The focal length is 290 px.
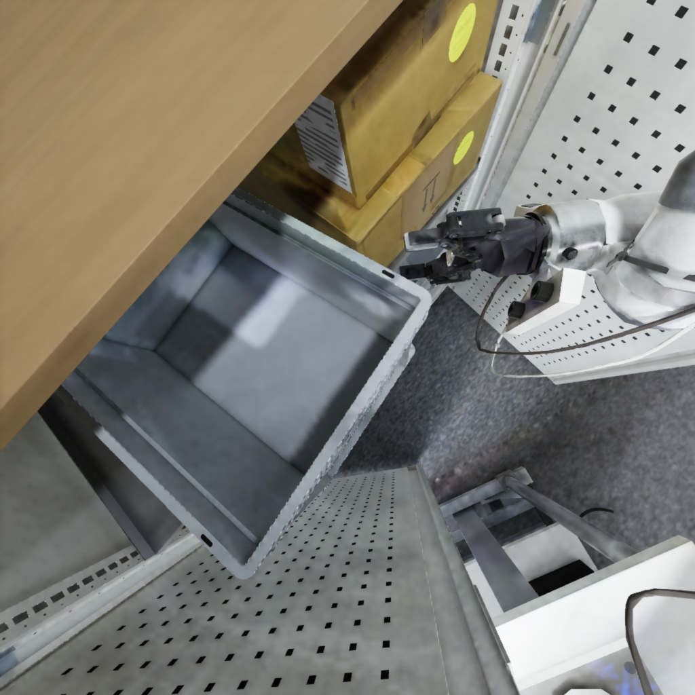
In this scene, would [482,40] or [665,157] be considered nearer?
[665,157]

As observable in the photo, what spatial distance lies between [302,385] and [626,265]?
0.578 meters

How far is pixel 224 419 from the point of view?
64.5 centimetres

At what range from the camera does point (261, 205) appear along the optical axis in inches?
16.54

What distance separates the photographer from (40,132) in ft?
0.854

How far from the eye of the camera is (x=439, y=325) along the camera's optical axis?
1390mm

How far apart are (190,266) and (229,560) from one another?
0.649 m

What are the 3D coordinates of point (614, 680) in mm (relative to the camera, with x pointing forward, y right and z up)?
(460, 427, -532)

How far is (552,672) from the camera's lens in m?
0.480

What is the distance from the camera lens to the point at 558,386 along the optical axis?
1251 millimetres

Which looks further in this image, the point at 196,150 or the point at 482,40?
the point at 482,40

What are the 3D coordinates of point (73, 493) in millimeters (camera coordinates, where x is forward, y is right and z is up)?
(691, -657, -351)

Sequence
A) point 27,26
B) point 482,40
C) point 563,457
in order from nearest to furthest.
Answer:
point 27,26 → point 482,40 → point 563,457

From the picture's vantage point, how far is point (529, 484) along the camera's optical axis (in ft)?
3.755

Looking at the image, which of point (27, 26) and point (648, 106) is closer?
point (27, 26)

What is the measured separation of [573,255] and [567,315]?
0.680m

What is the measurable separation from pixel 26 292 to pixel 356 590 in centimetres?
52.7

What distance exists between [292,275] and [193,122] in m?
0.450

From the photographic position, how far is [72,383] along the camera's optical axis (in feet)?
1.423

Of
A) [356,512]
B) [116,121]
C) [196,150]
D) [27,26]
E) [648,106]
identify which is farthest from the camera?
[356,512]

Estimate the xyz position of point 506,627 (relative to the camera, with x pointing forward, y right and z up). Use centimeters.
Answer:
(51.0, 28.2, -49.6)

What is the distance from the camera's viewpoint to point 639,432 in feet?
3.831

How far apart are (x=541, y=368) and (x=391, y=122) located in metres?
1.149
